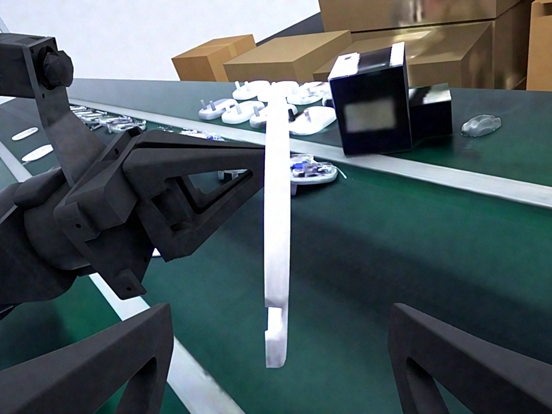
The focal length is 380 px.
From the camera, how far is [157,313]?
3.63 inches

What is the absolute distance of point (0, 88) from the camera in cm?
18.4

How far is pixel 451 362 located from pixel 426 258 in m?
0.425

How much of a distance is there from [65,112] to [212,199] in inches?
3.71

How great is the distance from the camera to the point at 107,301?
547 mm

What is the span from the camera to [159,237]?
8.67 inches

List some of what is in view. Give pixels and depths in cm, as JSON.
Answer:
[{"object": "white shell", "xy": [305, 124], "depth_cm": 82.3}, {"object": "black box-shaped machine", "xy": [375, 86], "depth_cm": 58.9}]

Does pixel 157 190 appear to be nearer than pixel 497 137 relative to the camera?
Yes

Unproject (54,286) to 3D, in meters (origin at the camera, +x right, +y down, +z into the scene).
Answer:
(-0.134, 0.048, 0.230)

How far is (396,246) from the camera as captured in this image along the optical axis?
496 millimetres

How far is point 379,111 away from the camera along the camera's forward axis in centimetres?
61.1

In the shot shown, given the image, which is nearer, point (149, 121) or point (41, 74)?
point (41, 74)

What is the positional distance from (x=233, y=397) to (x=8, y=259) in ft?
0.866

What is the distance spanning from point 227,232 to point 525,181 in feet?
1.421

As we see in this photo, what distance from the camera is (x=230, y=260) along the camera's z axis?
57.2cm

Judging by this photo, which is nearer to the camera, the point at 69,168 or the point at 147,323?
the point at 147,323

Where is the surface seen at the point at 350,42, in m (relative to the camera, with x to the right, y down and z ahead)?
(0.359, -0.788, 1.834)

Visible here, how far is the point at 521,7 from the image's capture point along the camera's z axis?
147.6 centimetres
